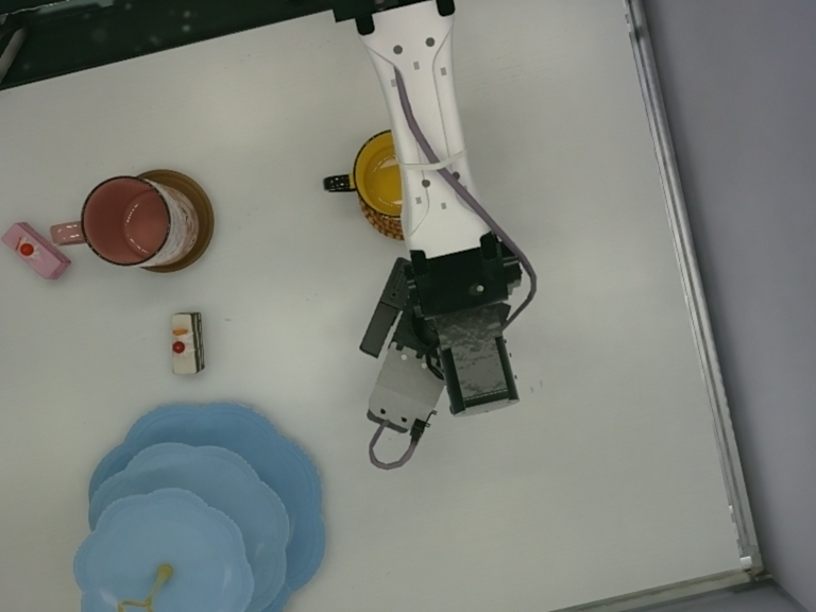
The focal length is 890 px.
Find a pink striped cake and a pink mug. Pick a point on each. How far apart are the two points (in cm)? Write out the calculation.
Pink striped cake: at (48, 253), depth ≈ 96.1 cm
Pink mug: at (132, 219), depth ≈ 97.8 cm
Gap across the image ≈ 9.3 cm
Depth gap = 97.8 - 96.1 = 1.7 cm
Distance = √(gap across the image² + depth gap²) = √(9.3² + 1.7²) = 9.5 cm
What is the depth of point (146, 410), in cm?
100.3
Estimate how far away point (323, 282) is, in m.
0.99
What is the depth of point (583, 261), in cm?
99.1
